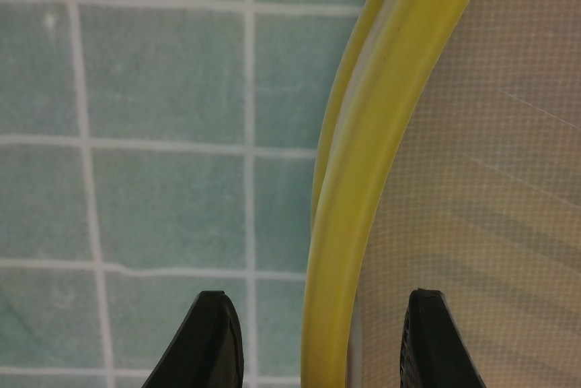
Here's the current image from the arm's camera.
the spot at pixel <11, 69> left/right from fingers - left: 9 centimetres
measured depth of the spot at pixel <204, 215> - 18 centimetres
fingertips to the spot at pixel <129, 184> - 9 centimetres
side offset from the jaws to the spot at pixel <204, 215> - left: 4 centimetres
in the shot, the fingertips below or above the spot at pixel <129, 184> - below
